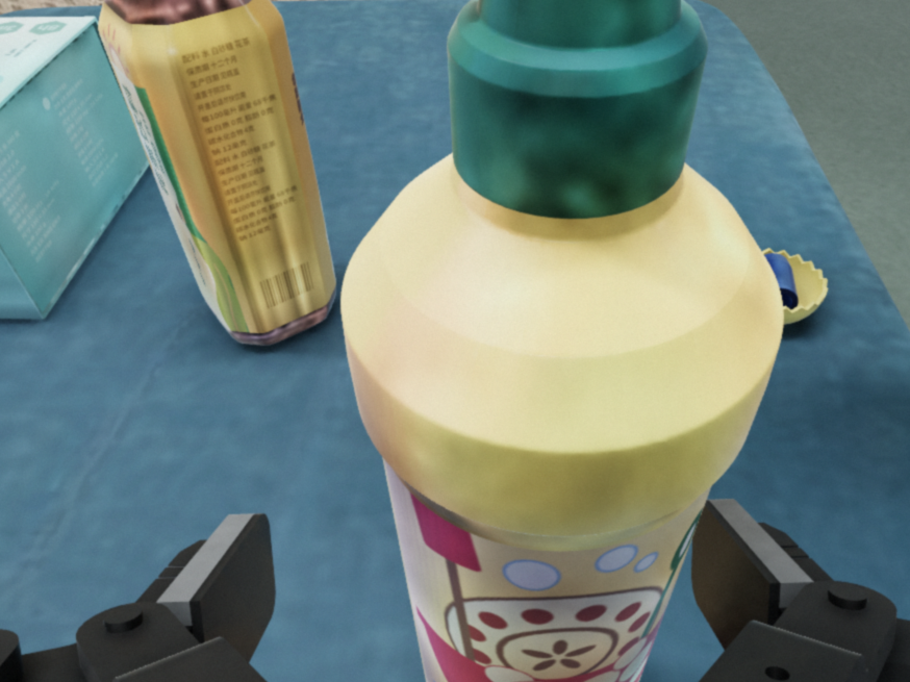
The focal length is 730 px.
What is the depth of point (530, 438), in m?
0.08
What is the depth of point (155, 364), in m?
0.35
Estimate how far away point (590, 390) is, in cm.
8.0
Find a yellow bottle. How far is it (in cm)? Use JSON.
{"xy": [488, 335], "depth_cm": 8.1}
